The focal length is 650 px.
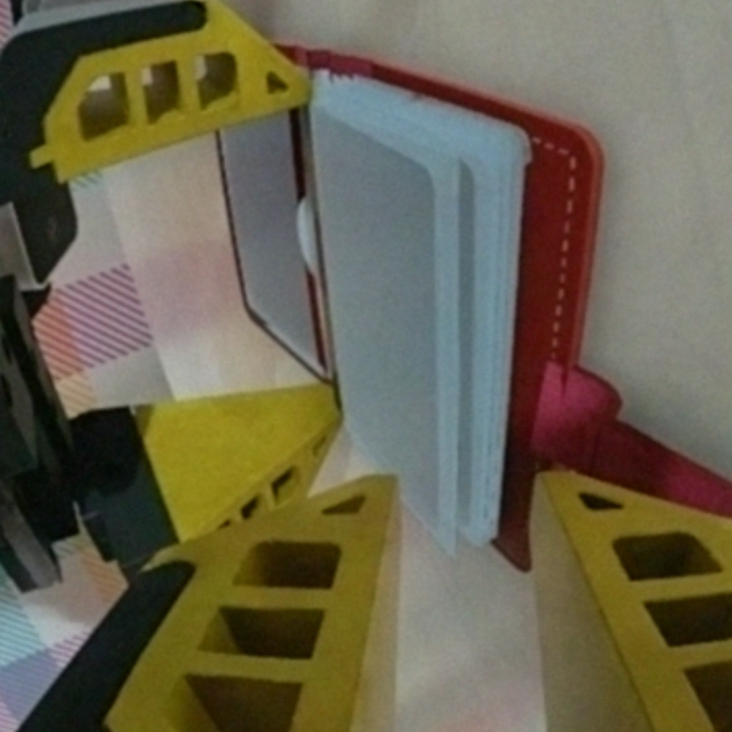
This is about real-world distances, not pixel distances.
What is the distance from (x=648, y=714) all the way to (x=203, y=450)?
0.15m

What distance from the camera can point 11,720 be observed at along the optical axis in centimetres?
60.5

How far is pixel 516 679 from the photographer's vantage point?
18.3 centimetres

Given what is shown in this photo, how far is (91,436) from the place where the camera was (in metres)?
0.18

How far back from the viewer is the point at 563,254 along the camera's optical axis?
94 mm

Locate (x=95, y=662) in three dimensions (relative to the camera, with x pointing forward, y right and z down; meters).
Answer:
(0.050, -0.024, 0.026)

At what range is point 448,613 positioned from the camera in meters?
0.21

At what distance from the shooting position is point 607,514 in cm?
7.3

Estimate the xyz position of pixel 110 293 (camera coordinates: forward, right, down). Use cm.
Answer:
(63.3, -26.5, -7.0)

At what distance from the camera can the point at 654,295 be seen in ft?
0.28

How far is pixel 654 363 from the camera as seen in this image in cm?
9.1

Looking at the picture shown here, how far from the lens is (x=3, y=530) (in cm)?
12.4

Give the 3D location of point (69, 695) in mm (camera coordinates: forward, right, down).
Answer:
(45, -25, 27)
